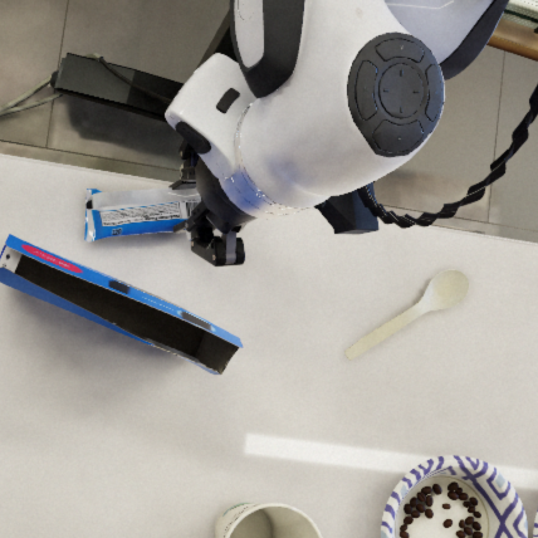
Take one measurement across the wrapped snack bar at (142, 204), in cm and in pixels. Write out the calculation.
True span ≈ 4.1 cm
Edge pixels: (142, 189), (142, 233)
Span in pixels = 233 - 189 = 44 px
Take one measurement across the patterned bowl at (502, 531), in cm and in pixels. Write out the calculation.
True span ≈ 14.8 cm
Edge pixels: (380, 529), (527, 529)
Span in pixels = 527 - 380 = 147 px
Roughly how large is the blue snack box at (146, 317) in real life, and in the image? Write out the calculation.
True span ≈ 20.5 cm
Edge pixels: (0, 255), (233, 355)
Span in pixels = √((233 - 0)² + (355 - 255)²) = 254 px
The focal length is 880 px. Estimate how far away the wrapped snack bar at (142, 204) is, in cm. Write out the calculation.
Depth = focal length · true span / span in pixels = 880 · 4.1 / 44 = 82.0 cm
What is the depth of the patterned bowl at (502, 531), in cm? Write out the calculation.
Depth = focal length · true span / span in pixels = 880 · 14.8 / 147 = 88.6 cm
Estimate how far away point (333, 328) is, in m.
0.875
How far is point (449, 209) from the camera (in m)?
0.689
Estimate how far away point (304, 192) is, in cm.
60.1
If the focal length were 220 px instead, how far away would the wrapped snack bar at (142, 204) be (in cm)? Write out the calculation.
Depth = focal length · true span / span in pixels = 220 · 4.1 / 44 = 20.5 cm
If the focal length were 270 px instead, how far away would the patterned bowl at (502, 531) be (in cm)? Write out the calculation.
Depth = focal length · true span / span in pixels = 270 · 14.8 / 147 = 27.2 cm
